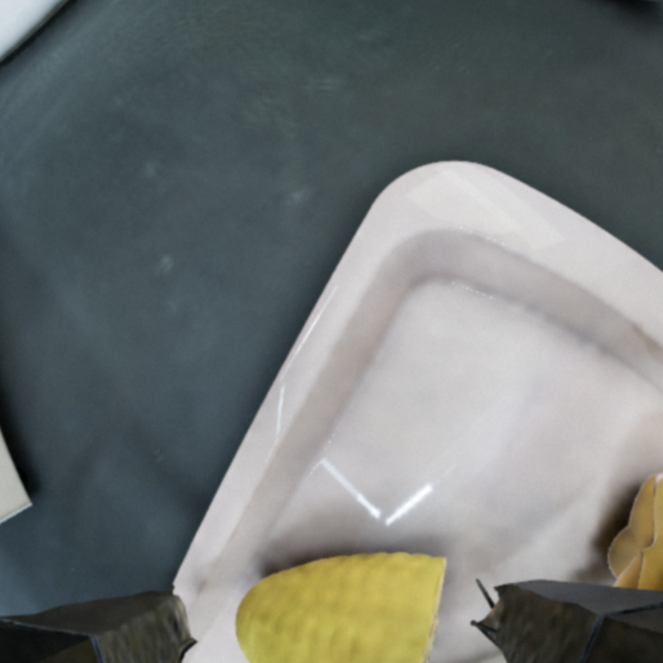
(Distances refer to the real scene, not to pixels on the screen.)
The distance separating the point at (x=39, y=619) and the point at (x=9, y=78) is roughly 17 cm.
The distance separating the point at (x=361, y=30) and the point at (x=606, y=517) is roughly 13 cm.
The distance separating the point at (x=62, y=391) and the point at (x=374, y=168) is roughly 9 cm.
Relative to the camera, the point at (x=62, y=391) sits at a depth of 8 cm.
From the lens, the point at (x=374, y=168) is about 7 cm away.
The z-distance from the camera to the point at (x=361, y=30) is 7 cm.
